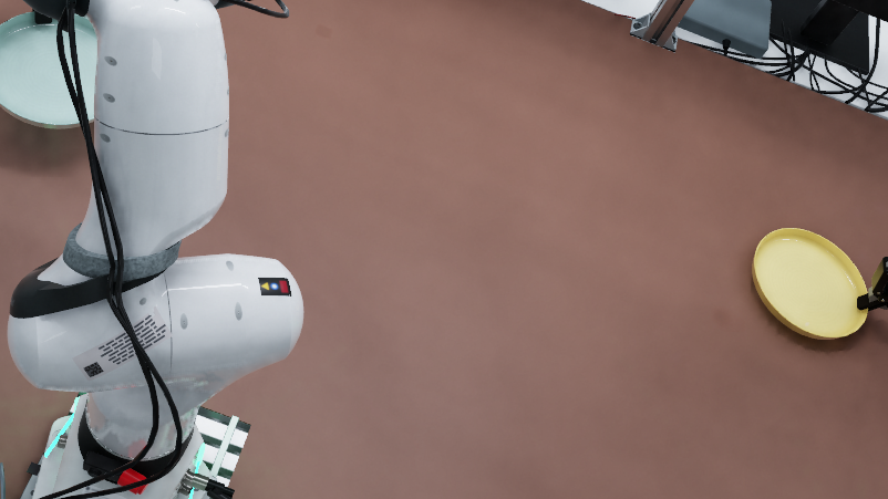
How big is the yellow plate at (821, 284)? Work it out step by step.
True size: about 18.4 cm
Opposite edges: (762, 238), (855, 331)
Apparent size = sqrt((855 - 762)^2 + (331 - 238)^2) = 132 px
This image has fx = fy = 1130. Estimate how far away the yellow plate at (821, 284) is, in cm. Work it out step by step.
Distance from the camera = focal length * true size / apparent size = 1130 * 18.4 / 132 = 157.5 cm
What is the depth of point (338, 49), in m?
1.713
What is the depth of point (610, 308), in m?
1.569
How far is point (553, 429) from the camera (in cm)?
143.4
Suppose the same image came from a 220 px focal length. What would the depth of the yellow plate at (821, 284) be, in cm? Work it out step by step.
Distance from the camera = focal length * true size / apparent size = 220 * 18.4 / 132 = 30.7 cm
